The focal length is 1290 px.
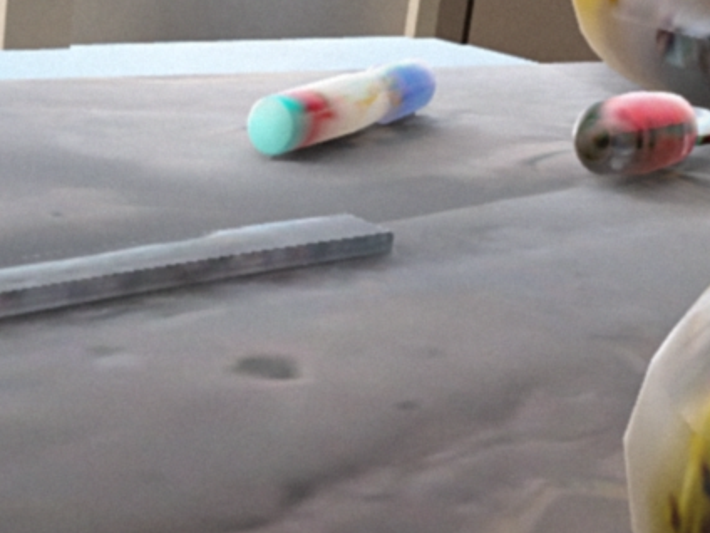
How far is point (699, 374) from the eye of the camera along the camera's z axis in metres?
0.148

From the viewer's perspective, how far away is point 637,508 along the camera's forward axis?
0.160m

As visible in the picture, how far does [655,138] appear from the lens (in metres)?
0.415

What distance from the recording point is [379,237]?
12.26 inches

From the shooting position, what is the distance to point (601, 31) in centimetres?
59.3

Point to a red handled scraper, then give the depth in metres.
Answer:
(613, 133), 0.400 metres

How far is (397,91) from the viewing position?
1.477 feet

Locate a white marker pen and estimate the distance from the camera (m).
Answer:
(285, 124), 0.387 m
